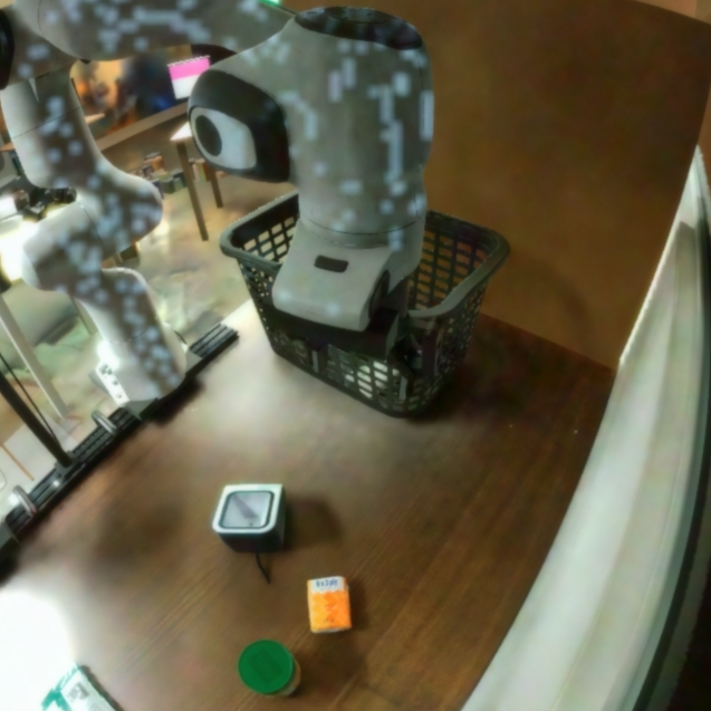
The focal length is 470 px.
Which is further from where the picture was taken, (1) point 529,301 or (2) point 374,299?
(1) point 529,301

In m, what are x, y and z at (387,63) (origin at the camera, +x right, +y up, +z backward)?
(0.020, 0.152, -0.210)

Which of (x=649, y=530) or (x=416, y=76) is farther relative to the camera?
(x=649, y=530)

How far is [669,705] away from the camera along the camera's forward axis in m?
0.137

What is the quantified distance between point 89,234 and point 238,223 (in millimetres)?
273

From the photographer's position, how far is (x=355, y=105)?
8.80 inches

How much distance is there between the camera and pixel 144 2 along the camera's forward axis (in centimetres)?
30.0

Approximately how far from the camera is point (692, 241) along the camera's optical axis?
0.585 meters

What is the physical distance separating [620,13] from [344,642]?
98.5 cm

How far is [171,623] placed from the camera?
0.547 m

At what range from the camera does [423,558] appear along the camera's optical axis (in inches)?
24.50

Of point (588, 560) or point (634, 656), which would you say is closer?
point (634, 656)

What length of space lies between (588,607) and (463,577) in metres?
0.370

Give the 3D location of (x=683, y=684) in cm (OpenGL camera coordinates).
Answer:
(15.9, -14.0, -13.9)

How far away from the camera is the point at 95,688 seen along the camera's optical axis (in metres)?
0.453

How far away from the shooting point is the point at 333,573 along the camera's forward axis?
2.000 feet

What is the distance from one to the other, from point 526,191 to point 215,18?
2.076 feet
